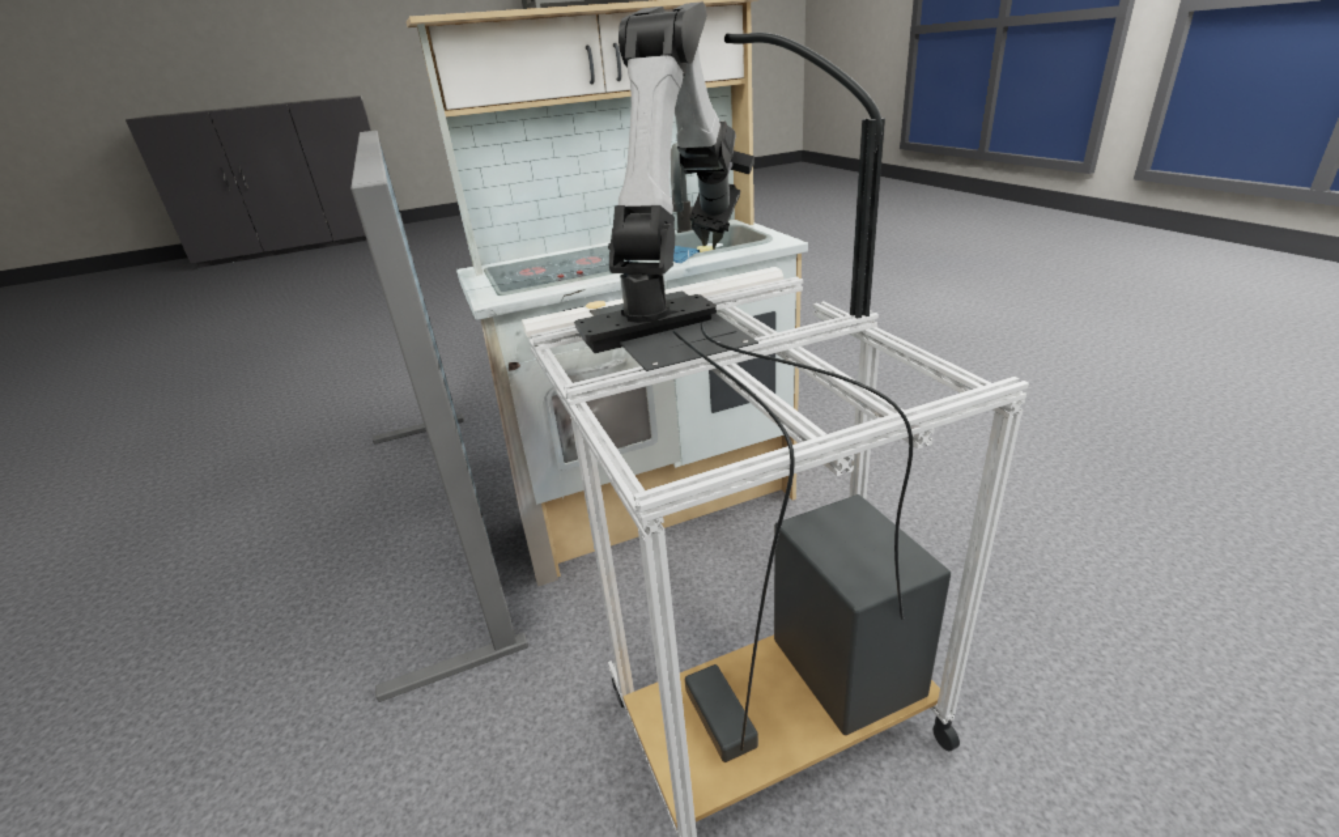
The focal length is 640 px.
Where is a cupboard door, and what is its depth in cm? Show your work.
Pixel: (538, 68)
Opposite edges: (438, 68), (599, 50)
Span in pixels = √((599 - 438)² + (68 - 50)²) = 162 px
True span ≈ 29.0 cm
Depth = focal length · true span / span in pixels = 640 · 29.0 / 162 = 114.6 cm
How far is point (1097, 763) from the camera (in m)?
0.979
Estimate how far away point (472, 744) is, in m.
1.088
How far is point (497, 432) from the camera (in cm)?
201.4
